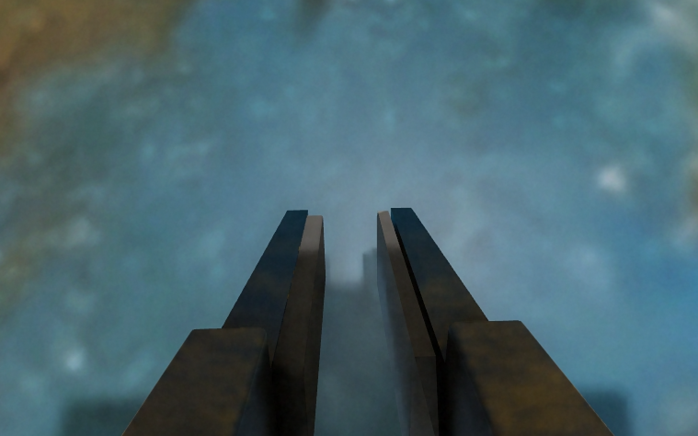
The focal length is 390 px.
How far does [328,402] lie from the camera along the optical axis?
0.372 ft

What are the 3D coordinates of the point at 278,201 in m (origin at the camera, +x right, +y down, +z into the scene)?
(-0.023, -0.005, 0.125)

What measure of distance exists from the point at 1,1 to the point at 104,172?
80 millimetres

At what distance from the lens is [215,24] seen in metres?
0.137

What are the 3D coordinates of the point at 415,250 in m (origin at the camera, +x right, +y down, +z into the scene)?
(0.010, 0.005, 0.059)

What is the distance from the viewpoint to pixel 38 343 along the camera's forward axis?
0.120 m

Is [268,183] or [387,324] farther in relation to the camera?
[268,183]

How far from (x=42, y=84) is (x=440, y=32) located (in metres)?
0.139

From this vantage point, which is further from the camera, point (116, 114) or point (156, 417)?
point (116, 114)

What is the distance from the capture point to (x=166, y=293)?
0.121 meters

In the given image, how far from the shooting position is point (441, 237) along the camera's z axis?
12.0 cm

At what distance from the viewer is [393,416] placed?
0.367 ft

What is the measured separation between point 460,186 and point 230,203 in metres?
0.074

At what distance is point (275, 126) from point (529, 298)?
9.7 centimetres

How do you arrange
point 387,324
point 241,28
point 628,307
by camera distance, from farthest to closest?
1. point 241,28
2. point 628,307
3. point 387,324

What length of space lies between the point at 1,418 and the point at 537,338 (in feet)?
0.531

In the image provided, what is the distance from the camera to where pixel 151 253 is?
0.124 m

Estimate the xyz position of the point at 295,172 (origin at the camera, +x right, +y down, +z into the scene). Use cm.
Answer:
(-1.7, -1.5, 12.6)

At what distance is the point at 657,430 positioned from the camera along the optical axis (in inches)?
4.26

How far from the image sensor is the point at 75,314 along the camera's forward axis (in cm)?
12.1

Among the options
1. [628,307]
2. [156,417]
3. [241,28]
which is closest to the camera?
[156,417]

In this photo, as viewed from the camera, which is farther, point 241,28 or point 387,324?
point 241,28

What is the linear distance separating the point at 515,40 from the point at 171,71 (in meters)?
0.118
